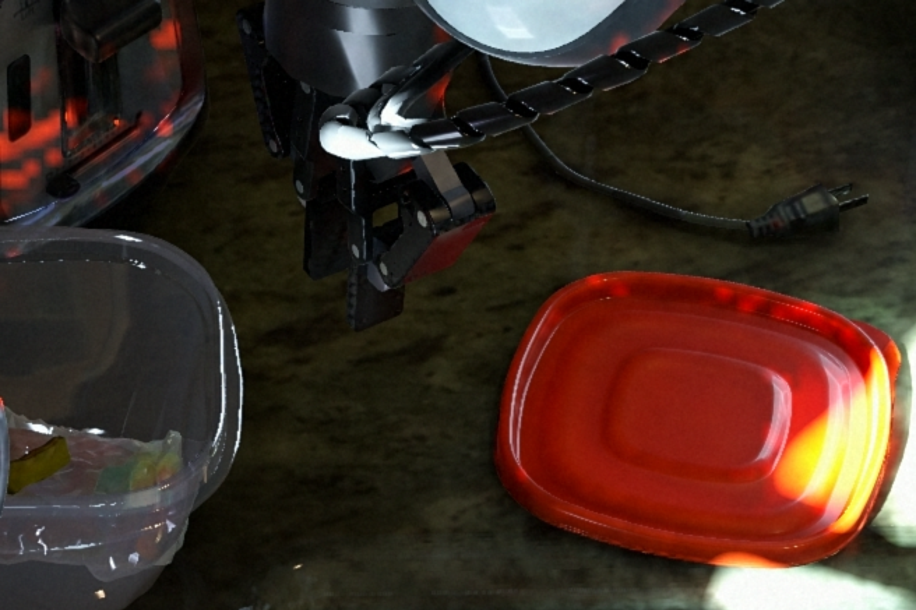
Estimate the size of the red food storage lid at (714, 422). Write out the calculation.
Actual size ≈ 15.8 cm
Endpoints: (505, 381), (887, 457)
Apparent size = √((887 − 505)² + (457 − 381)²) = 389 px
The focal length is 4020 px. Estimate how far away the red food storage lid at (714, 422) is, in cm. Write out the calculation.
Distance from the camera = focal length × actual size ÷ apparent size = 4020 × 15.8 ÷ 389 = 163.3 cm
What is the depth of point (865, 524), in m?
1.608
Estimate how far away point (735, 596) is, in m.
1.597
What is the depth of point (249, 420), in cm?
162.8
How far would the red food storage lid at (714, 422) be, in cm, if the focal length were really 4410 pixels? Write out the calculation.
Distance from the camera = focal length × actual size ÷ apparent size = 4410 × 15.8 ÷ 389 = 179.1 cm
